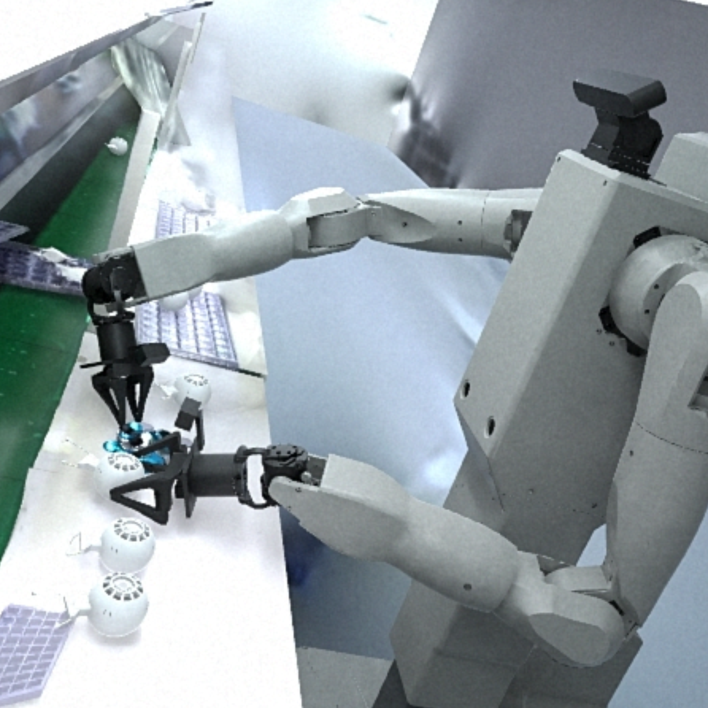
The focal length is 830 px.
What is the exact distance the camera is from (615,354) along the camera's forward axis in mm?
1137

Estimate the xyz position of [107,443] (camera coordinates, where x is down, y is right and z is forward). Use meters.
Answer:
(0.130, -0.359, 1.204)

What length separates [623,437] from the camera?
1.196 metres

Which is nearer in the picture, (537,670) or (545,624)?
(545,624)

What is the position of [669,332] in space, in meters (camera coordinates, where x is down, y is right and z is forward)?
(-0.026, 0.374, 0.998)

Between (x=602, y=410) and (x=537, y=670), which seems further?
(x=537, y=670)

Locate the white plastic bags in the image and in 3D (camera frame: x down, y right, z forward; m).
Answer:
(192,202), at (-0.469, -0.499, 2.544)

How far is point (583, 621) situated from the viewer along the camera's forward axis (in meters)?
1.062

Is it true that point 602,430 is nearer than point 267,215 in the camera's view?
Yes

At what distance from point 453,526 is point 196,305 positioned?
0.952 meters

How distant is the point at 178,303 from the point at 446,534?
2.846 feet

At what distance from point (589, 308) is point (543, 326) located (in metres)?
0.063

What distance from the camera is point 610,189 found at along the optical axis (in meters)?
1.041

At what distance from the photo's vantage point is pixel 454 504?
1372 mm

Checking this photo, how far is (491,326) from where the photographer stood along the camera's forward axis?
4.144 feet

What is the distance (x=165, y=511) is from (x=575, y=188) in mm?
685

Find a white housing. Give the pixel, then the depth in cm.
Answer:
[108,472], 106.4 cm

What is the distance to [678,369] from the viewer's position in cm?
97.1

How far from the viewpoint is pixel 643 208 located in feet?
3.463
